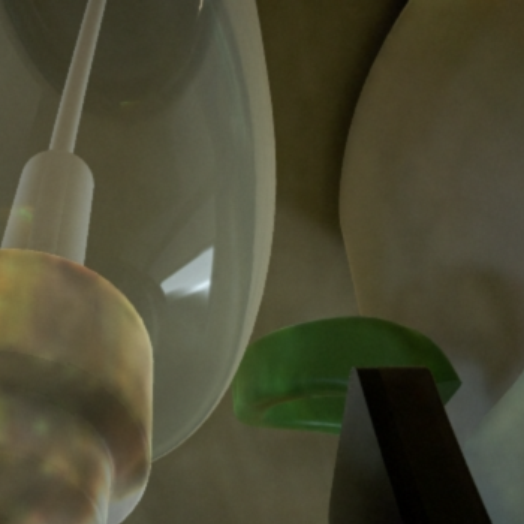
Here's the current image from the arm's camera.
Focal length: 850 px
[request] how far left or right do the fingers have to go to be in line with pixel (297,404)
Measure in cm.
[reply] 5 centimeters right.
[request] Estimate how far from the lens pixel (292,110) is. Measure in cm.
[reply] About 30 centimeters.
[request] What's the remaining forward stroke to pixel (297,404) in cm?
[reply] About 13 centimeters.
[request] Left or right of the claw is pixel (292,110)?
[reply] Right.
